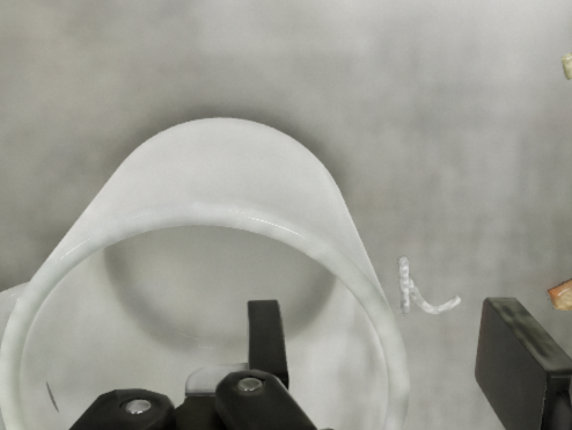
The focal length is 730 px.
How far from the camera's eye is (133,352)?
221 mm

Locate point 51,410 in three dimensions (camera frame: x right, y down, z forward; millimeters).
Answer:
(-53, 45, 162)

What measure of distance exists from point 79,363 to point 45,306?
38 mm

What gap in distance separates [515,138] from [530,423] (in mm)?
119

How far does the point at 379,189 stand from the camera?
24.1cm

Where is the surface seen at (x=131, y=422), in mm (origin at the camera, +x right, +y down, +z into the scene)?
(-24, 32, 109)

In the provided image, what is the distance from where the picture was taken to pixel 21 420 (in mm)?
146

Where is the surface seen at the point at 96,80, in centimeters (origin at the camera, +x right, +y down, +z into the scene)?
(-5.8, -4.1, 22.7)

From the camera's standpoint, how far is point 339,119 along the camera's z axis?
0.768 ft

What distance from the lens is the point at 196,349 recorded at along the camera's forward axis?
0.243 meters

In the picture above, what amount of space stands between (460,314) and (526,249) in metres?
0.031

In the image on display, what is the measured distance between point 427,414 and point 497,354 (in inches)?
4.55

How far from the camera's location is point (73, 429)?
4.24 inches

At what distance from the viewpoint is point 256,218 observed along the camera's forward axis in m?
0.135

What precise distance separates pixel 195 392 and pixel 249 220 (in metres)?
0.033

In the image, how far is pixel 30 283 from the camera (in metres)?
0.137

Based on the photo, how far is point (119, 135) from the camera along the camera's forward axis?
0.232m
